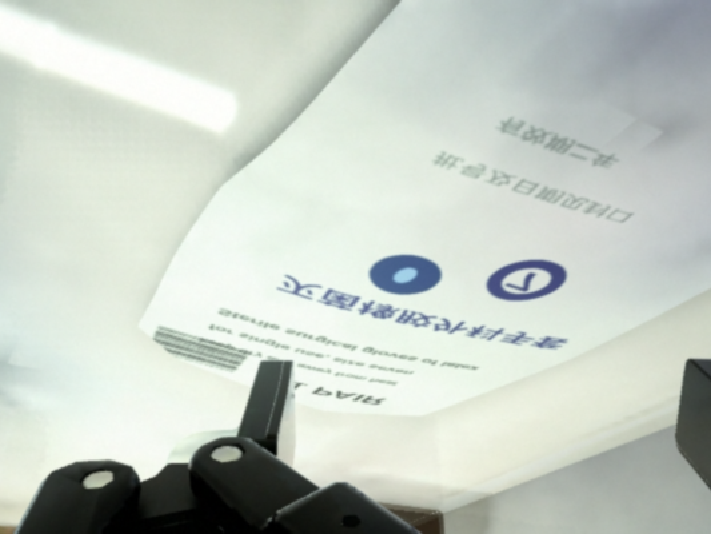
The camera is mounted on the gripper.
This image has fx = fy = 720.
The point at (282, 163) appears at a camera distance of 6.5 inches.
The depth offset of the point at (270, 102) relative to the point at (320, 521) is 2.8 inches.
The estimated depth of the point at (171, 339) from the camera is 9.6 inches.
In the depth comparison of the point at (26, 449) and the point at (131, 469), the closer one is the point at (131, 469).
